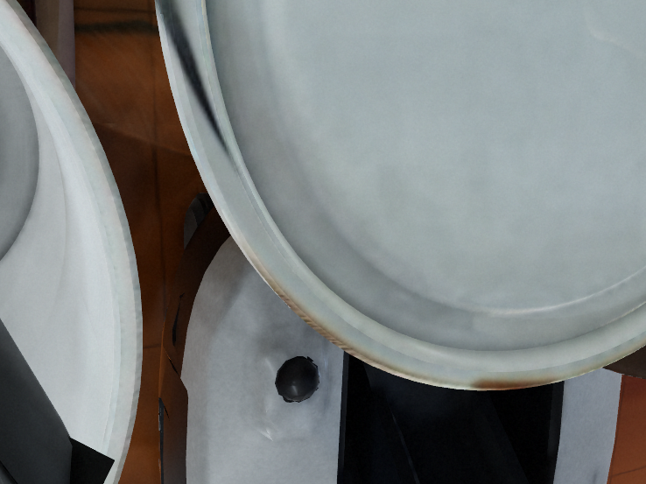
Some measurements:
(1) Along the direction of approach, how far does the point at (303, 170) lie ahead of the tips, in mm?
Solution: 96 millimetres.
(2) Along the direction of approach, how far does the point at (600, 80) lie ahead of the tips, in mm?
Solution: 158 millimetres.
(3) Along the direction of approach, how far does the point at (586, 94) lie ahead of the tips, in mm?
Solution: 153 millimetres.
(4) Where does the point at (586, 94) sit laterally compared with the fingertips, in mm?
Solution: Right 74 millimetres.
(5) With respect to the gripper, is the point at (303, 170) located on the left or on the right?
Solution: Left.
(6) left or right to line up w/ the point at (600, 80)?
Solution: Right.
